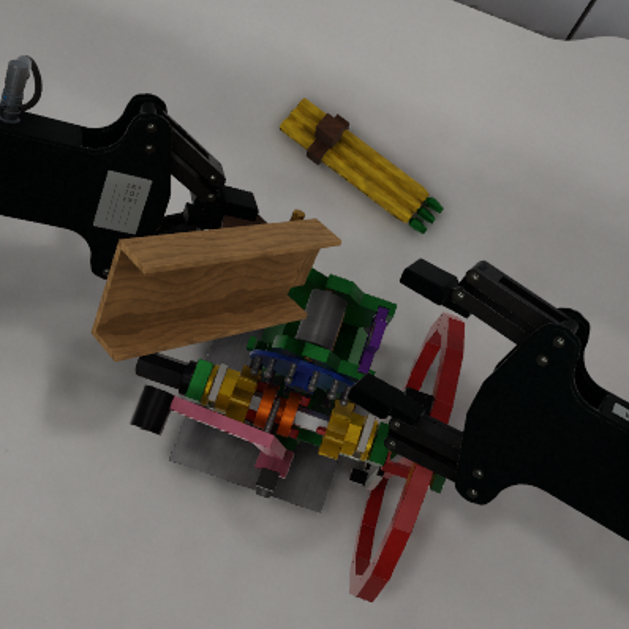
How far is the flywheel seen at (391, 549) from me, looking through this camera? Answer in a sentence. That's 435 millimeters.
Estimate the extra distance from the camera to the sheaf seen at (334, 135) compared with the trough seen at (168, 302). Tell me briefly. Roughly 259 millimeters.
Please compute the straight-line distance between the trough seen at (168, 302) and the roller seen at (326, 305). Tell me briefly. 137 millimeters or so.
